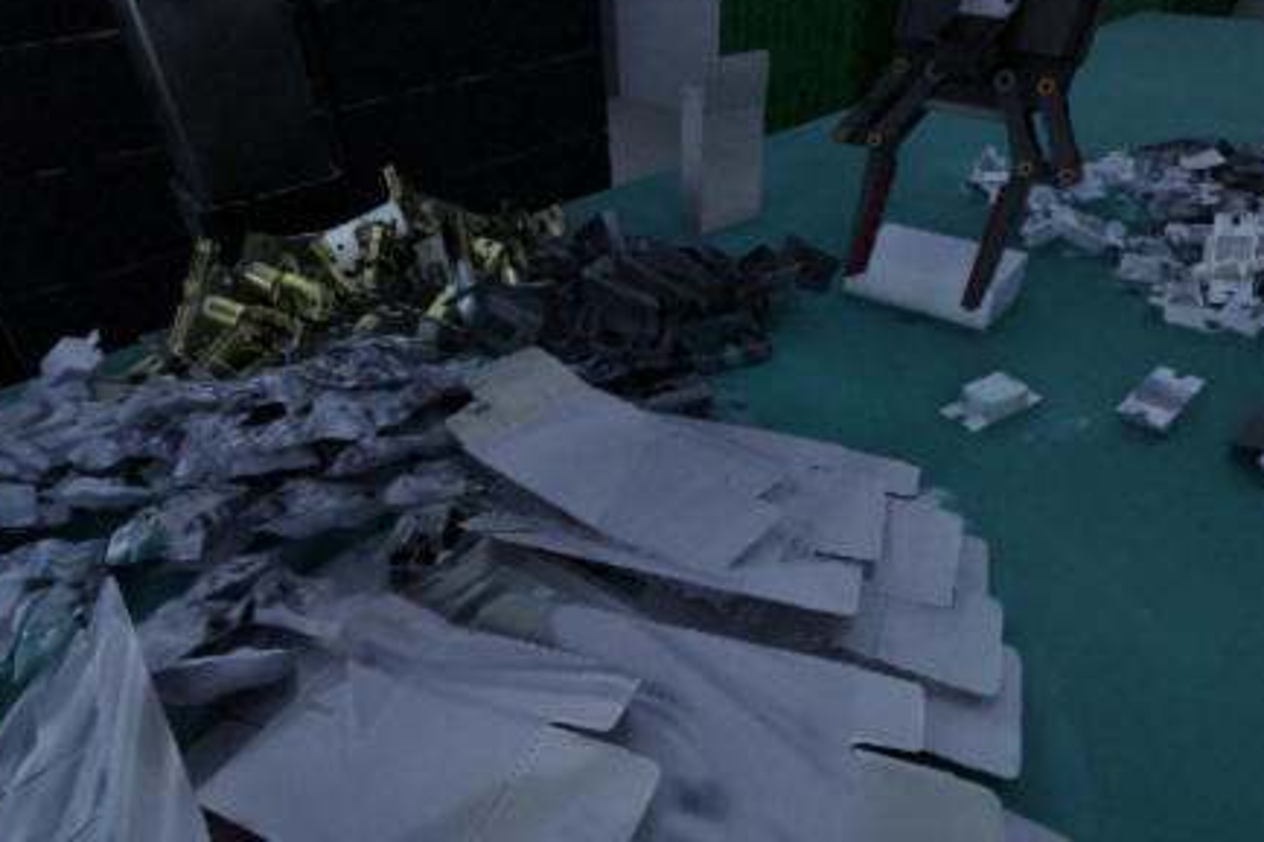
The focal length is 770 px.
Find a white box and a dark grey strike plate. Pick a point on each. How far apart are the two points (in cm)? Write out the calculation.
White box: at (712, 164), depth ≈ 69.7 cm
Dark grey strike plate: at (735, 353), depth ≈ 53.7 cm
Offset in the image plane ≈ 17.5 cm
Depth offset = 69.7 - 53.7 = 16.0 cm
Straight-line distance = sqrt(offset in the image plane^2 + depth offset^2) = sqrt(17.5^2 + 16.0^2) = 23.7 cm
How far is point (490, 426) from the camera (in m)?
0.42
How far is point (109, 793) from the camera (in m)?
0.26
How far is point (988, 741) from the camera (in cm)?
28.8
